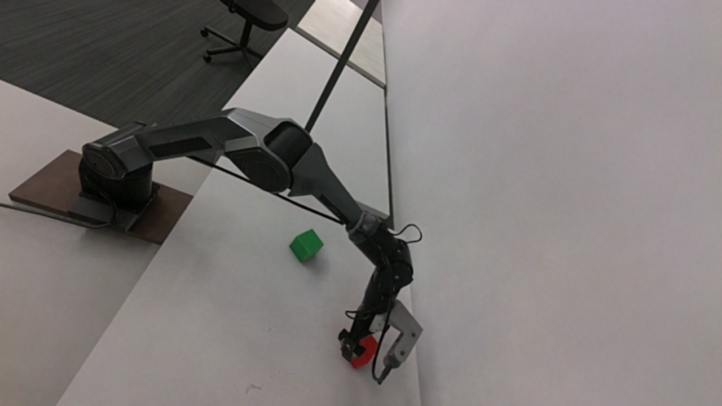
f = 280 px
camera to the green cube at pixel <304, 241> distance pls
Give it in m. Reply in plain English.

Estimated at 0.64 m.

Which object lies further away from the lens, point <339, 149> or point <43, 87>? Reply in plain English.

Point <43, 87> is deeper.

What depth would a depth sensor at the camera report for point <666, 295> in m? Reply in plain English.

Looks like 0.35 m.

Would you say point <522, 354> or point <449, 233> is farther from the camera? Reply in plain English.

That's point <449, 233>.

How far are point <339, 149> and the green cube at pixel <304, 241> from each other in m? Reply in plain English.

0.48 m or so.

